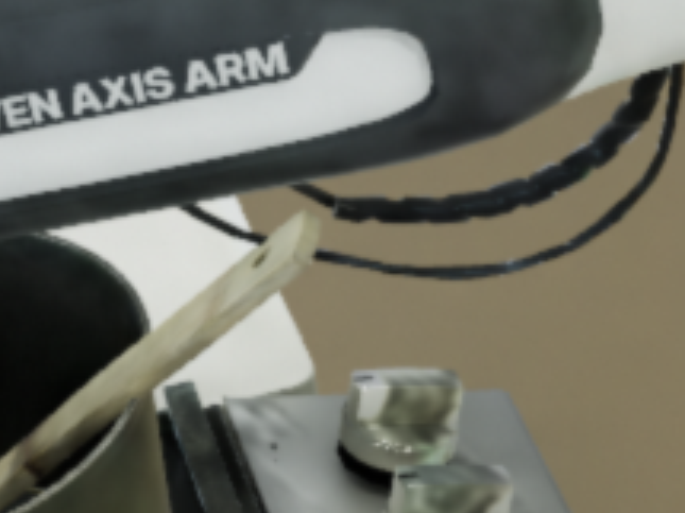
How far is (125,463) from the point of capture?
1.01 meters

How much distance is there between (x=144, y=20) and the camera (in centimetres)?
66.0

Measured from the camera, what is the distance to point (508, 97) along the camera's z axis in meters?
0.67

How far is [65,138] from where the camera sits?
67.8 centimetres

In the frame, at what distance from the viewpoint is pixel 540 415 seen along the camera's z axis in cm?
285.4

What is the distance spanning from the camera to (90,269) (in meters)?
1.08

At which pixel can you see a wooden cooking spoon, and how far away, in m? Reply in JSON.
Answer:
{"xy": [119, 390], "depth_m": 1.006}

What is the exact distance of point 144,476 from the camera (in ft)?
3.36

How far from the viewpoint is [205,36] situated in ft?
2.16

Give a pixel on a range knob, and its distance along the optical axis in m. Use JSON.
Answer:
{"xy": [466, 508], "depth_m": 1.289}
